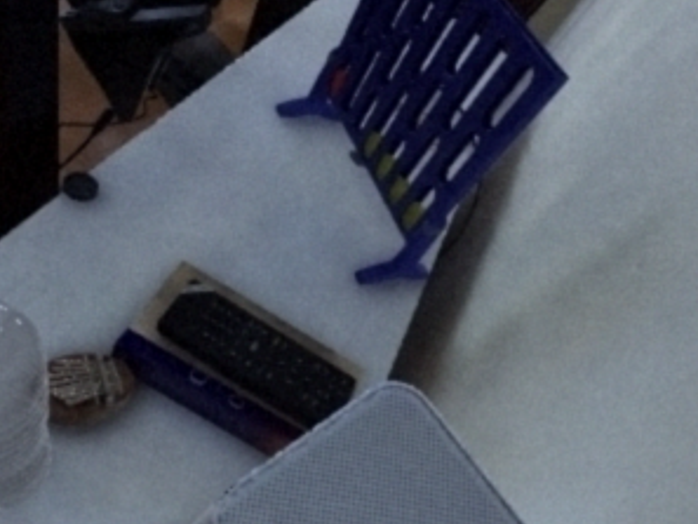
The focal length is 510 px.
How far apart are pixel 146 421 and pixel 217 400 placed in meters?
0.058

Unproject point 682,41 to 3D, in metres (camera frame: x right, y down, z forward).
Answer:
(0.330, -0.212, 0.633)

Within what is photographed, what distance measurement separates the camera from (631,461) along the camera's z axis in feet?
0.791

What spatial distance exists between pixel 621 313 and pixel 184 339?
0.952ft

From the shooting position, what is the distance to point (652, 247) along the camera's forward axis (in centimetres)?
37.0

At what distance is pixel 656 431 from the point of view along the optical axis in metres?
0.243

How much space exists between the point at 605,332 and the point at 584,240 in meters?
0.152

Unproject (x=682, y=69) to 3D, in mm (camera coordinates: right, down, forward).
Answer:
(300, -166, 569)

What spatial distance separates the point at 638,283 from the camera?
0.352m

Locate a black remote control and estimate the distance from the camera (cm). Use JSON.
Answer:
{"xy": [193, 320], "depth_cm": 37.4}

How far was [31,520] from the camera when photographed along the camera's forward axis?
280mm

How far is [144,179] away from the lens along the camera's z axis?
20.18 inches

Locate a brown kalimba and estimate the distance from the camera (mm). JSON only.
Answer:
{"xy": [99, 393], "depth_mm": 332}

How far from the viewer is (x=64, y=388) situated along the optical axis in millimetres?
321

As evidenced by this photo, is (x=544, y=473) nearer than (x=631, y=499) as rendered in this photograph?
No

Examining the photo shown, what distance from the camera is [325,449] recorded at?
193 millimetres

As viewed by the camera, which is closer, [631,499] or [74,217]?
[631,499]

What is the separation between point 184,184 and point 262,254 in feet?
0.368
